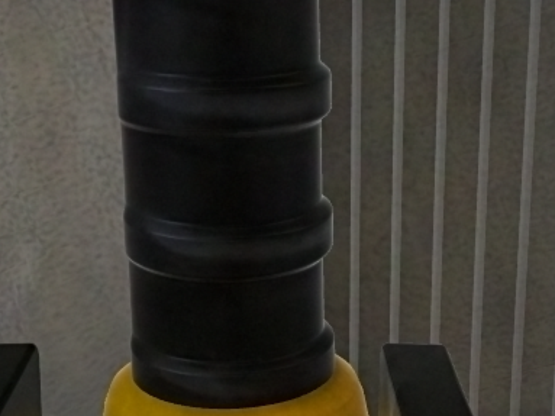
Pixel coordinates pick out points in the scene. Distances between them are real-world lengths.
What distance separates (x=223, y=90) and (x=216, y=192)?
2.0cm

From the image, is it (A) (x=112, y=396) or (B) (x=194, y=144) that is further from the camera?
(A) (x=112, y=396)

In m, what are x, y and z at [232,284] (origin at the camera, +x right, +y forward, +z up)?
(-0.009, 0.207, -0.015)

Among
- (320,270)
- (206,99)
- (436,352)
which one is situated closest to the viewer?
(436,352)

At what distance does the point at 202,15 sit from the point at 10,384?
4.18 inches

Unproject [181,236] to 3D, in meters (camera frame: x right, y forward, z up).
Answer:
(-0.019, 0.204, -0.006)

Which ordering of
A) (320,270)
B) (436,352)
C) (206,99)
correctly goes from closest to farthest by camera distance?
(436,352)
(206,99)
(320,270)

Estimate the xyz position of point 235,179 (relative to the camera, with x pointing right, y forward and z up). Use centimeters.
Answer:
(-0.8, 20.2, 0.6)

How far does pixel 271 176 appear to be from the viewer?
0.670 ft

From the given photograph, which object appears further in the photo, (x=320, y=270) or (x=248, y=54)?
(x=320, y=270)

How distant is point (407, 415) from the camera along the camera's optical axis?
0.096 metres

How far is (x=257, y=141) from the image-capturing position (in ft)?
0.661

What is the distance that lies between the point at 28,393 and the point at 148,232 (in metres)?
0.099

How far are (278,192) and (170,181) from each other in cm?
2.1

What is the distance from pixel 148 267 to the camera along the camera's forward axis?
0.210 m

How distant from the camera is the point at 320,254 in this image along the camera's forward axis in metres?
0.214

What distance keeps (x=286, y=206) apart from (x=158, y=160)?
27mm

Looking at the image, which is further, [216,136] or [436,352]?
[216,136]

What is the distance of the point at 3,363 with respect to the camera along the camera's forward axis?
108mm

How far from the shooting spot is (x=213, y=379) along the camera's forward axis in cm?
20.9

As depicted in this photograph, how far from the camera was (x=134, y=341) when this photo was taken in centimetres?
22.5

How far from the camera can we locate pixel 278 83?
0.199 meters

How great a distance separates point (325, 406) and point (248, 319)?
0.025 m
